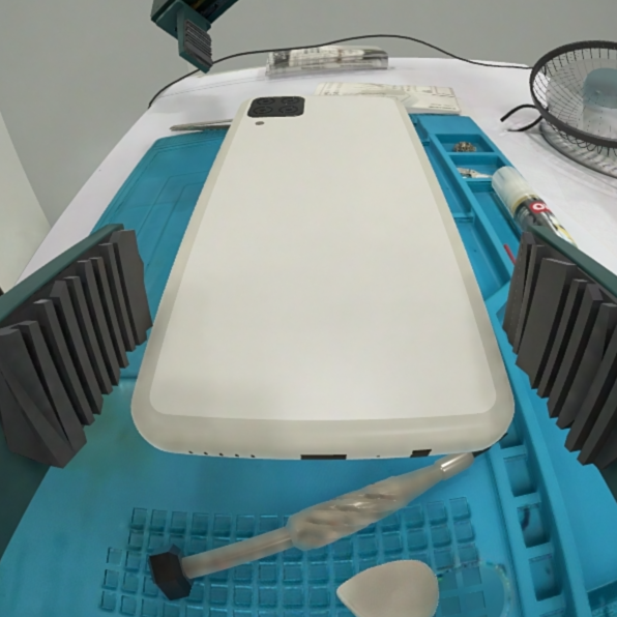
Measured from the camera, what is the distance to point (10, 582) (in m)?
0.104

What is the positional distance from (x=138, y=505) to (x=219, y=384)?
9.1 cm

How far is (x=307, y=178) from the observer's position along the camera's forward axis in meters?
0.123

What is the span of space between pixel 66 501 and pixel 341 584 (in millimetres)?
108

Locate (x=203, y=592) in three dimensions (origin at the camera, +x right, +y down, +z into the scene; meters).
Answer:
(-0.035, 0.093, 0.108)

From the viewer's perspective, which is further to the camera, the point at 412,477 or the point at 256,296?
the point at 412,477

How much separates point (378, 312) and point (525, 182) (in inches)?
7.45

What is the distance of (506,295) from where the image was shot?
0.561 feet

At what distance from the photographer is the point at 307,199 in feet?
0.377

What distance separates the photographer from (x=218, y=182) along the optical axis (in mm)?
123

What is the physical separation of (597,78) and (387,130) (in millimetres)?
271

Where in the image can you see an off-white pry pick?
[403,607]

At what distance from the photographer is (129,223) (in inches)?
10.33

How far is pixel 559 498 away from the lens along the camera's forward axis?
10.6cm

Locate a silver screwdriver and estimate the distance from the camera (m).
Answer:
(344, 517), 0.112 m

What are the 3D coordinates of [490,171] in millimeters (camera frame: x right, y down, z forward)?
(133, -100, 267)

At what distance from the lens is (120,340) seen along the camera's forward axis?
0.072 metres

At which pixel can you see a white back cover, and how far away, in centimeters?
(348,298), 9.0 centimeters

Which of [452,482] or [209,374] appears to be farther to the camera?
[452,482]

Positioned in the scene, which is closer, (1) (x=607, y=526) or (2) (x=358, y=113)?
(1) (x=607, y=526)
